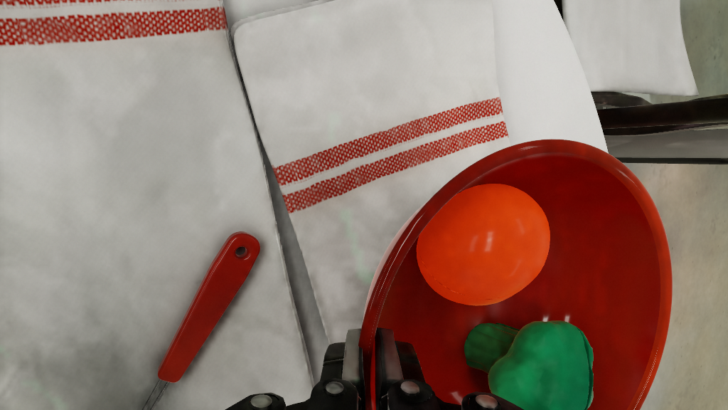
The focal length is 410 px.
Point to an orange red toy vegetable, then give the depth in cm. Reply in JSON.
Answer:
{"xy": [459, 259], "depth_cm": 15.5}

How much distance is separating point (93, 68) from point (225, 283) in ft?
0.348

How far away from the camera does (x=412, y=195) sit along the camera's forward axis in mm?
232

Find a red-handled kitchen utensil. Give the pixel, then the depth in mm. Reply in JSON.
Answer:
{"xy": [194, 334], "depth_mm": 190}

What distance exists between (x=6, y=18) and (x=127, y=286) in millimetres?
115

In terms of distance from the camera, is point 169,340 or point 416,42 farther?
point 416,42

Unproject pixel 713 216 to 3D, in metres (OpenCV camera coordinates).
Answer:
(1.283, 0.043, 1.516)

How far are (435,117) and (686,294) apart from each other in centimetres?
175.2

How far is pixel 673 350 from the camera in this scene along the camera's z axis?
1519 mm

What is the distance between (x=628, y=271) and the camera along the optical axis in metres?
0.201

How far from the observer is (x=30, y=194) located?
16.5 centimetres

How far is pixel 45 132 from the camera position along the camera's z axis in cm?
16.6

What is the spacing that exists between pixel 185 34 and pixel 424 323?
0.172 m

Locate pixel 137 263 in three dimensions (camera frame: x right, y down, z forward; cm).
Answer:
(-10.1, 2.6, 18.4)

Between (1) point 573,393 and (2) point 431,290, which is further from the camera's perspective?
(2) point 431,290

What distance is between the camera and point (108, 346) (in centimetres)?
18.2

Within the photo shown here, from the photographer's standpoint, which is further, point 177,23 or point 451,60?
point 451,60

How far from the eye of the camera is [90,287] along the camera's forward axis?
17.7 cm

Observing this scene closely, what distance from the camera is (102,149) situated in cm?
17.4
